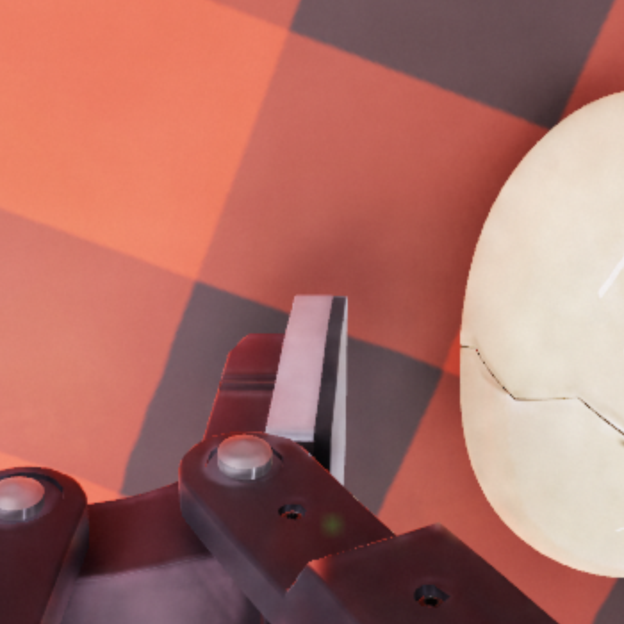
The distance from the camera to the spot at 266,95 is 0.184 m.
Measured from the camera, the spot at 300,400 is 0.131 m away.
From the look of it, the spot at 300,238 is 0.192 m from the camera.
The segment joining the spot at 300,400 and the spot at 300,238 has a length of 0.064 m.
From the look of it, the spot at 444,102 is 0.182 m from the camera.
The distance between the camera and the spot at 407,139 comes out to 0.185 m.
